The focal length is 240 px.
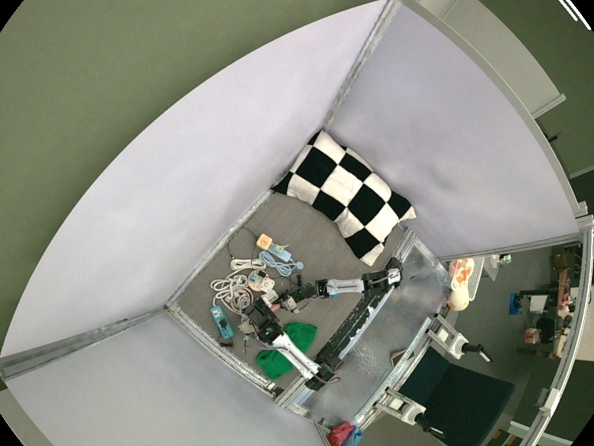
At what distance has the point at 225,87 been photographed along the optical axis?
0.329 m

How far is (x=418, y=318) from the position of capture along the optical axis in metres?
1.241

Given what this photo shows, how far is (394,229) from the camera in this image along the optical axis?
1.322m

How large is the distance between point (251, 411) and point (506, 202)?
1.330 metres

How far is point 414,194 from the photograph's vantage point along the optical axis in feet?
3.615

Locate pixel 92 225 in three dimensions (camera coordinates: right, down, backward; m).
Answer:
(-0.299, 0.003, -0.267)

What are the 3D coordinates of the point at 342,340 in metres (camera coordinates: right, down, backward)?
(0.236, 0.605, -1.145)

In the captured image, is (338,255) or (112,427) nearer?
(112,427)

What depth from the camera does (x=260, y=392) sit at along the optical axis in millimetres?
1030

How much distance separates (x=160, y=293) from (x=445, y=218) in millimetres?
1349

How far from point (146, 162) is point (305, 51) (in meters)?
0.380

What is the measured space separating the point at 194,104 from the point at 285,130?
19.13 inches

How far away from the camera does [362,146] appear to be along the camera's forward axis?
1107 mm

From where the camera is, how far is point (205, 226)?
0.791 m

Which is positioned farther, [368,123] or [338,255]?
[338,255]

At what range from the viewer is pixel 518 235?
746mm

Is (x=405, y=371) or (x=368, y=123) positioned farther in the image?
(x=405, y=371)
